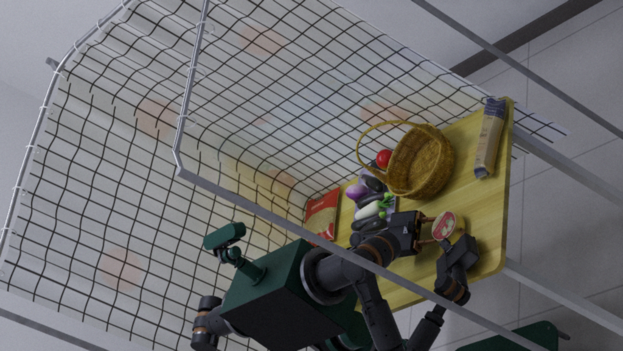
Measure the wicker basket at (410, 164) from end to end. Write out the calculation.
Physical size ≈ 29.4 cm
Endpoints: (376, 124), (442, 187)
Apparent size = √((442 - 376)² + (187 - 124)²) = 91 px
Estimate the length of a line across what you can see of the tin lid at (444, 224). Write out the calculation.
Physical size ≈ 9.9 cm
Endpoints: (435, 240), (453, 212)
Apparent size = √((453 - 435)² + (240 - 212)²) = 33 px
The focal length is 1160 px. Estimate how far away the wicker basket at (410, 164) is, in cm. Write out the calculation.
Depth = focal length · physical size / apparent size = 1160 · 29.4 / 91 = 374.8 cm
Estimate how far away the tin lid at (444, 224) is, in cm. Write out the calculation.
Depth = focal length · physical size / apparent size = 1160 · 9.9 / 33 = 348.0 cm
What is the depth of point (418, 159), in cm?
378.9
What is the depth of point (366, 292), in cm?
300.8
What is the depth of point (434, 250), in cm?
353.7
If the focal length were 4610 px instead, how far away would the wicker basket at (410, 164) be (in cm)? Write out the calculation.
Depth = focal length · physical size / apparent size = 4610 · 29.4 / 91 = 1489.4 cm
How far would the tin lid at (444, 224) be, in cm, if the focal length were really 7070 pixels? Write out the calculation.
Depth = focal length · physical size / apparent size = 7070 · 9.9 / 33 = 2121.0 cm
